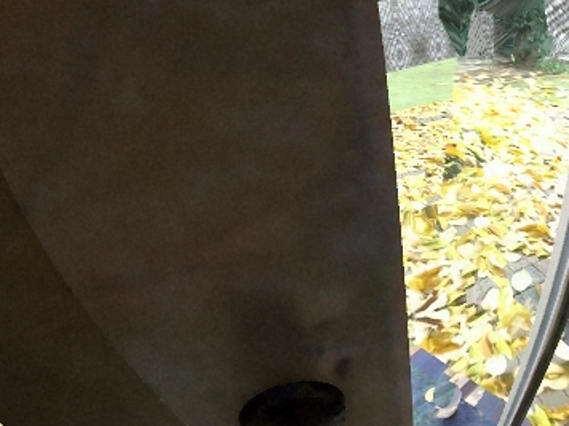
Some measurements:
hey which is further back, the spot at pixel (115, 222) or the spot at pixel (206, 374)
the spot at pixel (206, 374)
What's the z-distance of the spot at pixel (35, 176) from the camera?
11.3 cm
Find the real distance, not the image one, between the spot at pixel (277, 302) and the spot at pixel (354, 364).
6.7 cm
What is the depth value of the spot at pixel (285, 63)?
11.3 cm
